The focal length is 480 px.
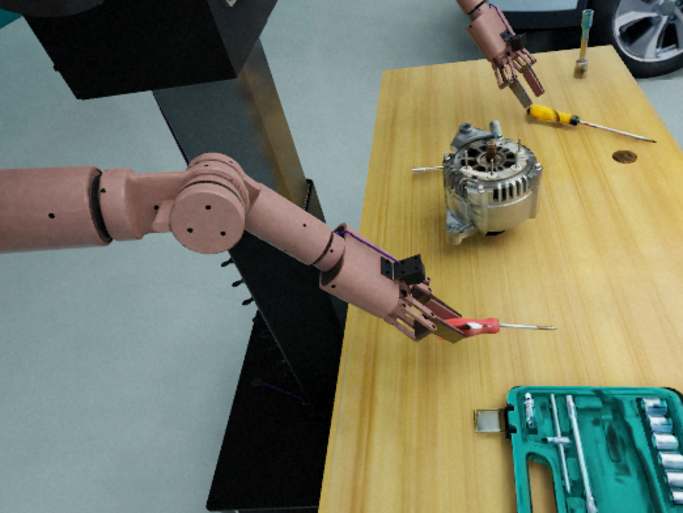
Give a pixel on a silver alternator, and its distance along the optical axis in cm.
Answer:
[496,160], 71.4 cm

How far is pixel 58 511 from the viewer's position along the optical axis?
1.50m

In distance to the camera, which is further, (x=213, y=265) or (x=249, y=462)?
(x=213, y=265)

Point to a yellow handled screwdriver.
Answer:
(554, 115)

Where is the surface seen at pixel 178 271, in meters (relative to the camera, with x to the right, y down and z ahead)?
(-0.699, 0.070, 2.180)

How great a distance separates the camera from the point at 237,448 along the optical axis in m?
1.15

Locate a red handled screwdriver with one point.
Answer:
(466, 326)

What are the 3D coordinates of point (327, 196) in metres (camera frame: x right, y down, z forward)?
(-0.057, -0.285, 2.347)

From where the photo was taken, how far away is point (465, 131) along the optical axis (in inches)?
30.35

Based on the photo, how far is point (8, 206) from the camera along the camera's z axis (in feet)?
1.27

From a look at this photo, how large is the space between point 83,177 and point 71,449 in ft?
5.15

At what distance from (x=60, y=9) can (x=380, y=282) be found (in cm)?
35.1

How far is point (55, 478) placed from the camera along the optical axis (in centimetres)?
157.7

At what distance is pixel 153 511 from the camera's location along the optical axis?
1.42 m

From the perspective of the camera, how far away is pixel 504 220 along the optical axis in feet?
2.33

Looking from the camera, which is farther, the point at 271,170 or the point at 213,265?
the point at 213,265

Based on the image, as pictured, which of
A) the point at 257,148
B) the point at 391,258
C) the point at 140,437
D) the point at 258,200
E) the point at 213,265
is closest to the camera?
the point at 258,200

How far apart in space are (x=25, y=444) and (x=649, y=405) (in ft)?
6.20

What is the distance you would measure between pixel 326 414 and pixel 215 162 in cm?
84.3

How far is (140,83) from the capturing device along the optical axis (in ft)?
1.73
